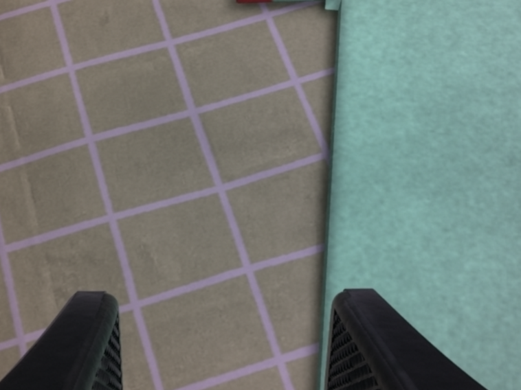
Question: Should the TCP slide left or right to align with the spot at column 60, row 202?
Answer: Left.

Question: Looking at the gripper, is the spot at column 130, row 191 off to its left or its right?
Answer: Left.

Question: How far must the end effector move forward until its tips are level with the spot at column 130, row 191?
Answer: About 199 mm.

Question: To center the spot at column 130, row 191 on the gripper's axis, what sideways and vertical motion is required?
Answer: Left 31 mm, down 64 mm.

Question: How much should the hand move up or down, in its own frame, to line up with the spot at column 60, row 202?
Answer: Down 68 mm.

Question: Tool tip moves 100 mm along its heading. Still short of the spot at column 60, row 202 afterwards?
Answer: Yes.

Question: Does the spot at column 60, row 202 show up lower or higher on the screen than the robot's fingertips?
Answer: Higher.

